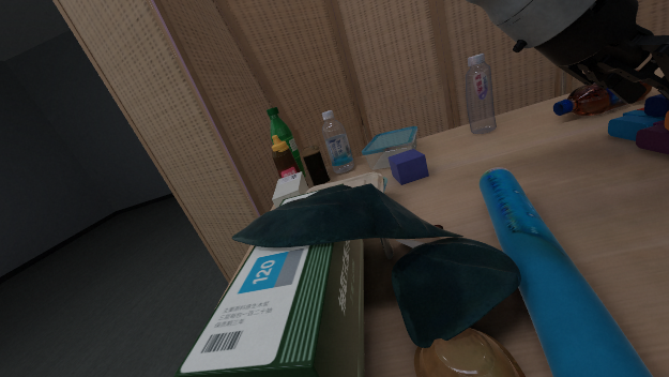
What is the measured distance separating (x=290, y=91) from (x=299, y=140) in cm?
24.1

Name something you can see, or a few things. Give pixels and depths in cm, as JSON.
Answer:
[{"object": "blue toy block", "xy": [635, 122], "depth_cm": 38.1}, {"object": "purple toy block", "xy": [659, 135], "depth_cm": 33.9}, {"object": "clear water bottle", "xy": [338, 137], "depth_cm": 65.4}, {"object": "teal rimmed container", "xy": [408, 137], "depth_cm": 61.2}, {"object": "long blue rolled package", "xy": [578, 338], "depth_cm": 15.1}, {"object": "purple box", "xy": [405, 166], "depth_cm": 49.4}]

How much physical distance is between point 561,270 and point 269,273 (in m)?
0.226

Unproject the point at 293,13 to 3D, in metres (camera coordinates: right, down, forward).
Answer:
(-0.198, -0.843, 1.216)

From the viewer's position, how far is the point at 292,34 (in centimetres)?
122.3

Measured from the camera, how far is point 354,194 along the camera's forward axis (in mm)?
258

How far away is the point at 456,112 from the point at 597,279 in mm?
1369

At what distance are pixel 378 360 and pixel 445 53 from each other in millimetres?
1475

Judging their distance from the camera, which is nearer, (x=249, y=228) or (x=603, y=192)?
(x=249, y=228)

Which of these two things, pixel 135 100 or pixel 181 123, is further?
pixel 135 100

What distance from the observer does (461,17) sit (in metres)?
1.231

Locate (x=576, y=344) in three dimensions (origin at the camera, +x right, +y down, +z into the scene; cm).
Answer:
(14.2, 9.2, 15.0)

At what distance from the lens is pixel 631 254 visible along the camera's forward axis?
0.232 m

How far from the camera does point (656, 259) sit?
22.1cm

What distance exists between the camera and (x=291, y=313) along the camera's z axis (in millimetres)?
161

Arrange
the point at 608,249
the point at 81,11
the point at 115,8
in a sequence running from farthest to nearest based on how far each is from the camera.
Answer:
1. the point at 81,11
2. the point at 115,8
3. the point at 608,249

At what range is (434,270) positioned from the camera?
221 mm

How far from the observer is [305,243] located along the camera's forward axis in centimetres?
22.1
